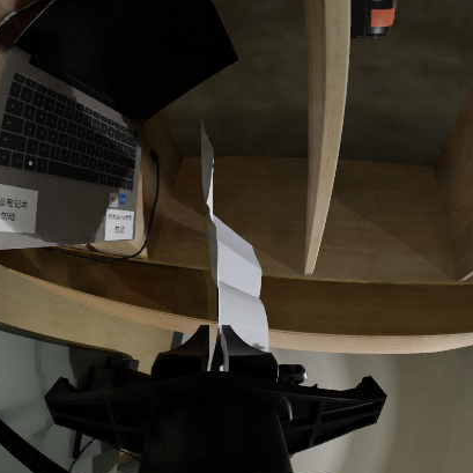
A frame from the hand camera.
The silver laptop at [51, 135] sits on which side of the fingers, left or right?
left
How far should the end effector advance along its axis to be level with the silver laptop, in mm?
130
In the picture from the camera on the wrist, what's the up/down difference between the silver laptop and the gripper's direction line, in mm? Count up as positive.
+181
